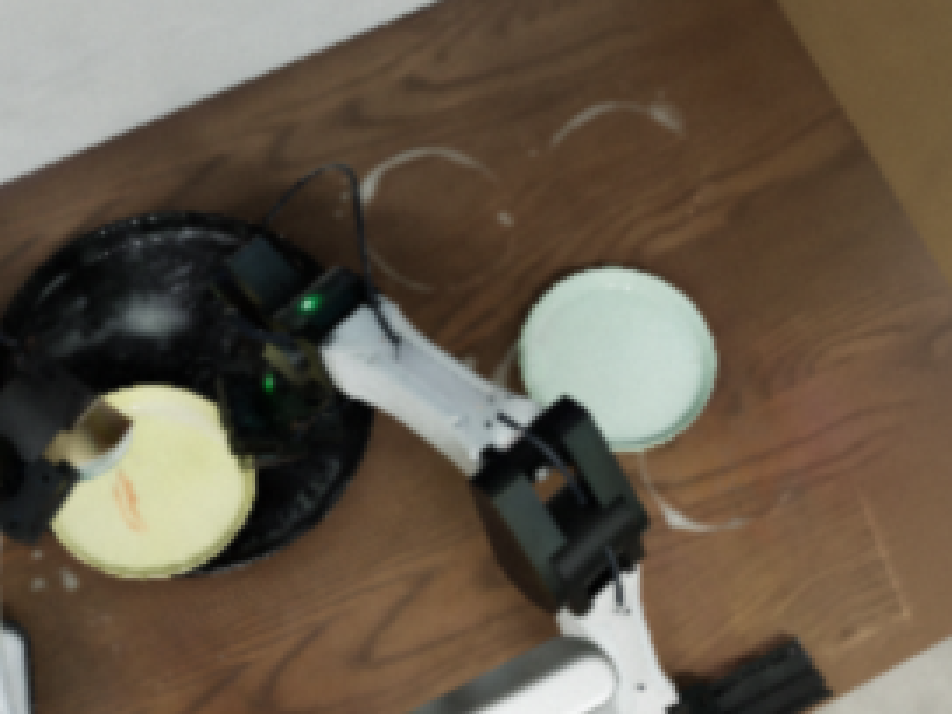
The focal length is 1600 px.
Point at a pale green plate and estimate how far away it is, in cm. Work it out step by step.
Pixel: (589, 334)
Opposite edges: (539, 304), (705, 405)
Apparent span = sqrt((705 - 539)^2 + (405 - 304)^2) = 194 px
Physical span: about 18.5 cm
Depth = focal length * physical span / apparent span = 1600 * 18.5 / 194 = 152.6 cm
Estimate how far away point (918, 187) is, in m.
1.567
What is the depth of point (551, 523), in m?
1.050
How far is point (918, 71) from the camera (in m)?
1.488
